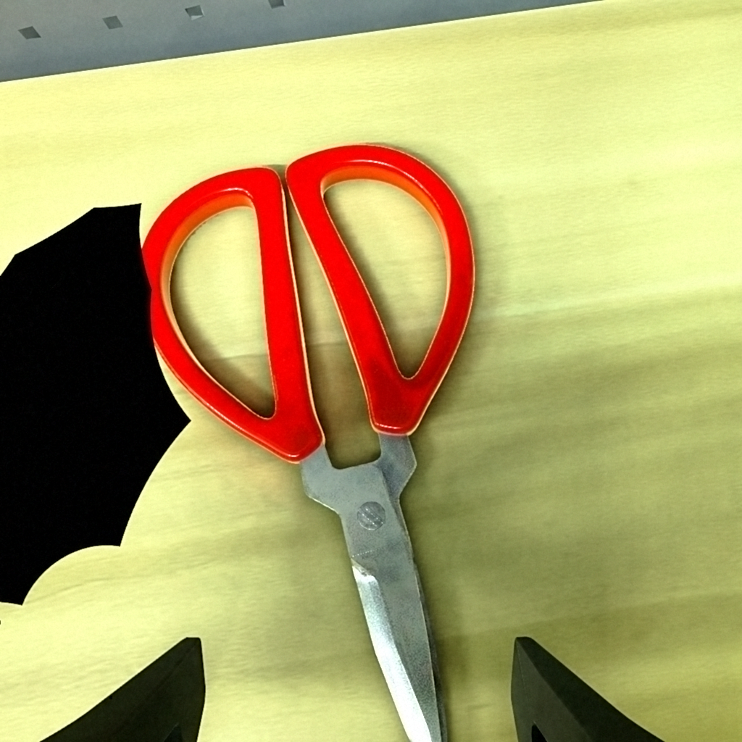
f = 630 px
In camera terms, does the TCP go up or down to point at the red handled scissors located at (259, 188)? up
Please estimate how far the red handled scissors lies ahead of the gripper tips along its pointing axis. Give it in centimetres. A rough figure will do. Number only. 8
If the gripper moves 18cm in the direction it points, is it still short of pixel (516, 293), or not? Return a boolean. False
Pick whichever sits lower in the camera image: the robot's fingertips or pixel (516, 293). The robot's fingertips
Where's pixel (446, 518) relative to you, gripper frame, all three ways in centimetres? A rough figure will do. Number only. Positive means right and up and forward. 2, 1, 4
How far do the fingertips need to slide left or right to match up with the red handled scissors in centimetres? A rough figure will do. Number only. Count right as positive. -3
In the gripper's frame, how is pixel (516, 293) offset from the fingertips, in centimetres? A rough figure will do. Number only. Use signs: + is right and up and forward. 4, 6, 7
